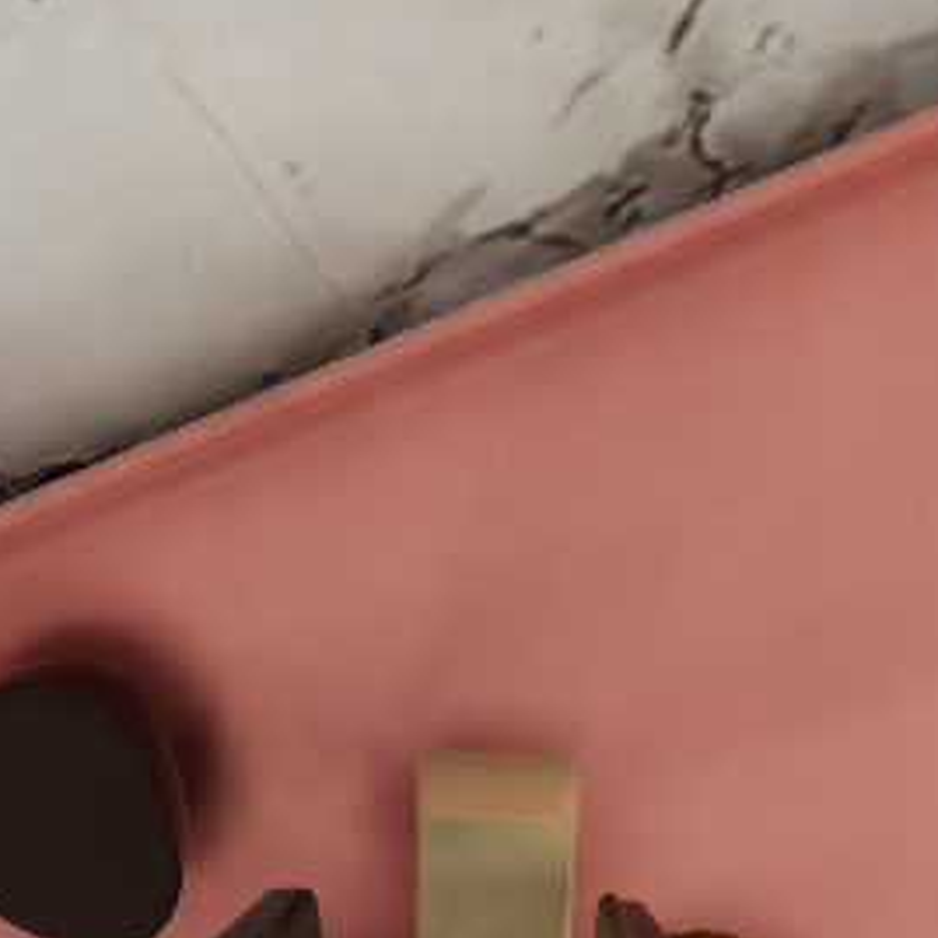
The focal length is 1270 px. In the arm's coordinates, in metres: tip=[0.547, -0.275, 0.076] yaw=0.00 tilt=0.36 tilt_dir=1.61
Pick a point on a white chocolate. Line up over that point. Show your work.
White chocolate: pixel (467, 806)
Where the gripper would land: (465, 818)
Gap right in the image ≈ 0.000 m
Gap up in the image ≈ 0.000 m
Image right, in the arm's axes = (cos(yaw), sin(yaw)) = (cos(0.00), sin(0.00)) = (1.000, 0.000)
Image up, in the arm's axes = (-sin(yaw), cos(yaw)) = (0.000, 1.000)
Move = gap right × image right + gap up × image up = 0.000 × (1.000, 0.000) + 0.000 × (0.000, 1.000) = (0.000, 0.000) m
Goal = tip + move = (0.547, -0.275) + (0.000, 0.000) = (0.547, -0.275) m
Length of the move = √(0.000² + 0.000²) = 0.000 m
Lined up before moving (within 0.02 m)? 0.000 < 0.02, so yes
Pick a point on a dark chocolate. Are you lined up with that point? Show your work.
Dark chocolate: pixel (26, 810)
Where the gripper would land: (465, 818)
Gap right in the image ≈ -0.053 m
Gap up in the image ≈ 0.000 m
Image right, in the arm's axes = (cos(yaw), sin(yaw)) = (cos(0.00), sin(0.00)) = (1.000, 0.000)
Image up, in the arm's axes = (-sin(yaw), cos(yaw)) = (0.000, 1.000)
Move = gap right × image right + gap up × image up = -0.053 × (1.000, 0.000) + 0.000 × (0.000, 1.000) = (-0.053, 0.000) m
Goal = tip + move = (0.547, -0.275) + (-0.053, 0.000) = (0.494, -0.275) m
Length of the move = √((-0.053)² + 0.000²) = 0.053 m
Lined up (within 0.02 m)? 0.053 ≥ 0.02, so no
